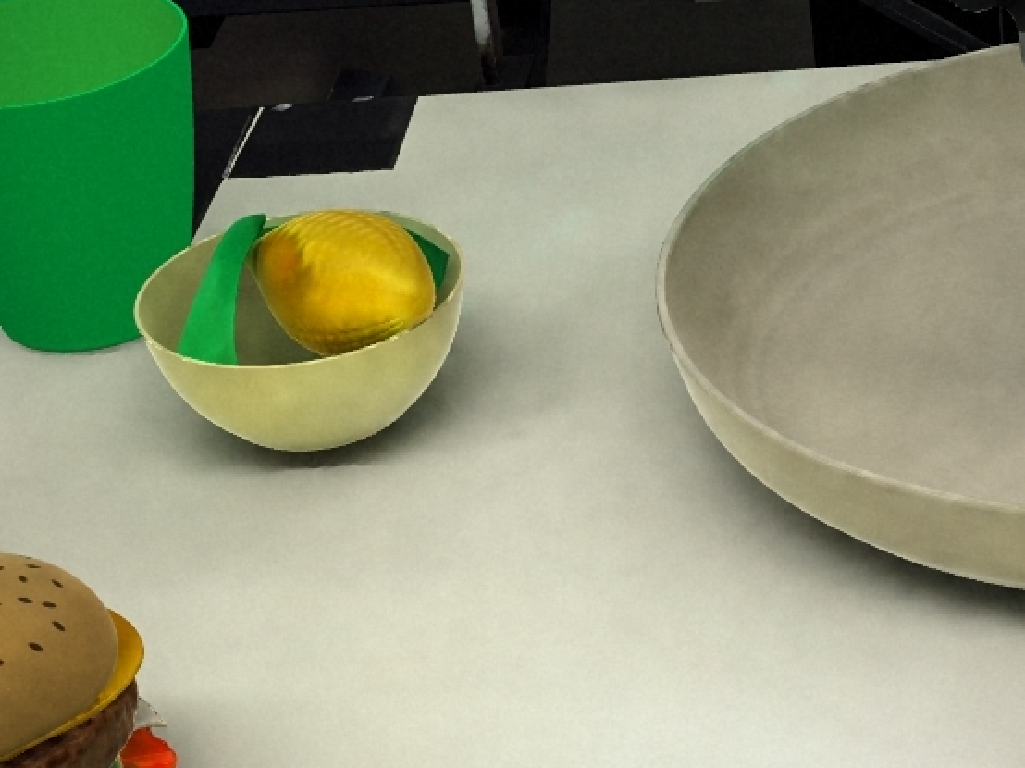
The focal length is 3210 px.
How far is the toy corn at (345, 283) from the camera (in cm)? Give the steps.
Physical size ~ 6.2 cm
Edge pixels: (198, 292), (443, 278)
Size in the image = sqrt((443 - 198)**2 + (292 - 278)**2) = 245 px
Distance = focal length * physical size / size in the image = 3210 * 6.2 / 245 = 81.2 cm
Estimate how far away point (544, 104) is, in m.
0.96
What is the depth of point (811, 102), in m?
0.94
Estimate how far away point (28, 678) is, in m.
0.62
